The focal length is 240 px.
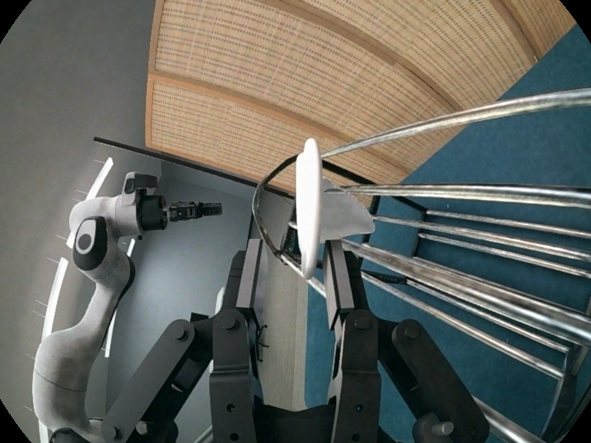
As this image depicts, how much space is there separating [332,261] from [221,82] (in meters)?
1.048

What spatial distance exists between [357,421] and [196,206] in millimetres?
421

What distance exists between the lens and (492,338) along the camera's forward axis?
0.176 m

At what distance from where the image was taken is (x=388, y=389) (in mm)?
457

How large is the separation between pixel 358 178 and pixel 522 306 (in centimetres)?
38.2

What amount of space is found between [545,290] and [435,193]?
349 mm

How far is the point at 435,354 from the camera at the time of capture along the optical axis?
2.51 inches

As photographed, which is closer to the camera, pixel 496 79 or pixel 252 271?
pixel 252 271

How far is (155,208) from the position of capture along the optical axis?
40.1 cm

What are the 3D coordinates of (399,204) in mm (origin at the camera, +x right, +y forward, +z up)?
(296, 634, 49)

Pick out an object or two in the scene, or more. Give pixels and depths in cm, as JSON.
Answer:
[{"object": "white slipper", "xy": [320, 218], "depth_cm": 9.8}]

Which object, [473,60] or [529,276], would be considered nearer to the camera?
[529,276]

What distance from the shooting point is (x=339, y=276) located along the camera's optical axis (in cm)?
9.2

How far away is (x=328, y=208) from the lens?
31.7 cm

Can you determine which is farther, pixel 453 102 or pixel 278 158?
pixel 278 158

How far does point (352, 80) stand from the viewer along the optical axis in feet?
2.761

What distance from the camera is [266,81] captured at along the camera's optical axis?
2.873ft

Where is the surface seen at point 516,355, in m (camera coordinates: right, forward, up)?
(0.228, 0.139, -0.138)
